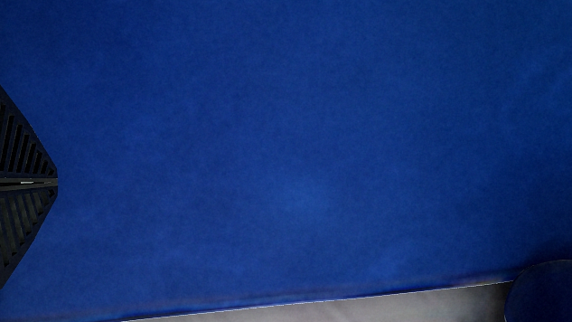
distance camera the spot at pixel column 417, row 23 29.1cm.
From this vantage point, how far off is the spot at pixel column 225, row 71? 26.0cm.
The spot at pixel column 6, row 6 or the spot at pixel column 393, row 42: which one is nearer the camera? The spot at pixel column 6, row 6.
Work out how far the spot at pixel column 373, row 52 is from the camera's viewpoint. 28.4cm.
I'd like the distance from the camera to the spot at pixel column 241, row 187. 26.1cm.
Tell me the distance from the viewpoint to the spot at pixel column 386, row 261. 28.3cm.
